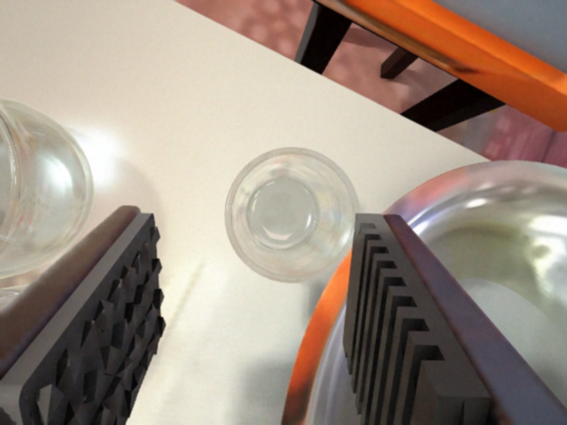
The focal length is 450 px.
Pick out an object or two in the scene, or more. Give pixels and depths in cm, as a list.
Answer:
- small glass [291, 214]: 20.5 cm

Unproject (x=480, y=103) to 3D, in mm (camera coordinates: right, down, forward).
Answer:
(133, -74, 301)

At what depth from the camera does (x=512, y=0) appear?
183mm

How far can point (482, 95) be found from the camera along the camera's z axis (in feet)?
0.95

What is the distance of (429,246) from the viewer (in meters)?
0.22

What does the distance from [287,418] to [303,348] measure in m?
0.03

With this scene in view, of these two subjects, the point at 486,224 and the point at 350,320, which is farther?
the point at 486,224

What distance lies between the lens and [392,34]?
0.774 ft

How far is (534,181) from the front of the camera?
0.620 ft

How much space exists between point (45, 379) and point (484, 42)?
22.8 centimetres

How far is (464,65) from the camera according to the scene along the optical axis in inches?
9.15

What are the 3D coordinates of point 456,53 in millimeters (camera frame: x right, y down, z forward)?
(87, -80, 225)

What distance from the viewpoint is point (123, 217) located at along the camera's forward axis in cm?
6.3

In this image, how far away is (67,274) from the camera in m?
0.05

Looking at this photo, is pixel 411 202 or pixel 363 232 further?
pixel 411 202

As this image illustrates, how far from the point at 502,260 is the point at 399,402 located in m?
0.20

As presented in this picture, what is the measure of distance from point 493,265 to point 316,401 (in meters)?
0.11

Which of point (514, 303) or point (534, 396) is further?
point (514, 303)
